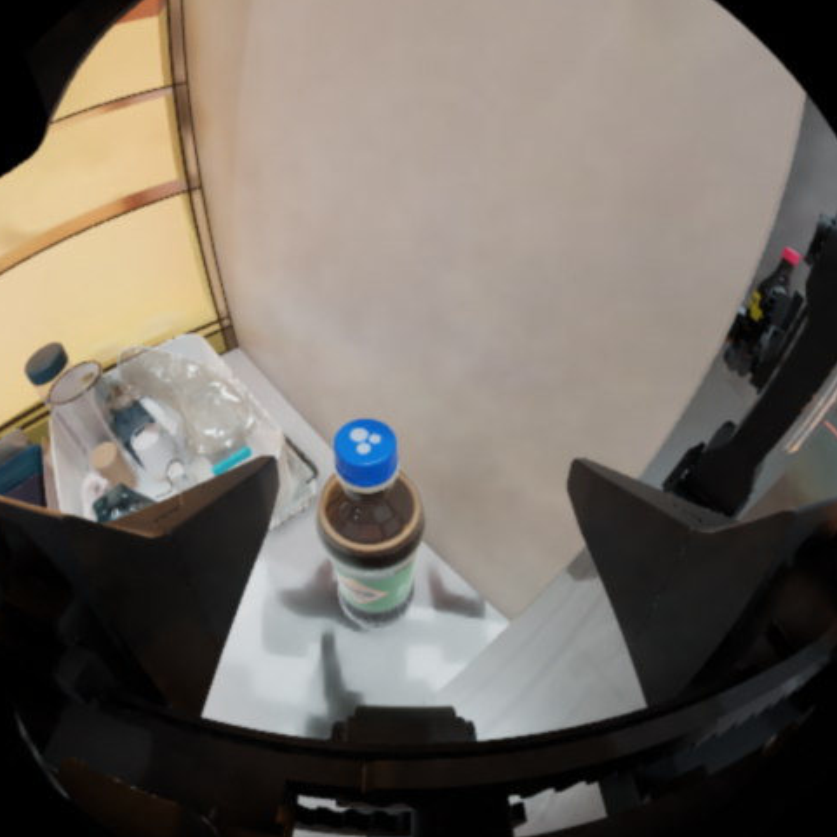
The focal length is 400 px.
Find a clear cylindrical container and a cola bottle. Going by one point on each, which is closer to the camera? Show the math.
Clear cylindrical container: at (110, 462), depth ~ 36.8 cm
Cola bottle: at (374, 554), depth ~ 19.9 cm
Comparison: 19.9 < 36.8
Closer: cola bottle
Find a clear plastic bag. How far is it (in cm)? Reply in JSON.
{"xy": [216, 430], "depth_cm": 38.7}
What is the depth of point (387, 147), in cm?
18.2
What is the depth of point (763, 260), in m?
0.464
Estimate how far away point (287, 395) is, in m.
0.528
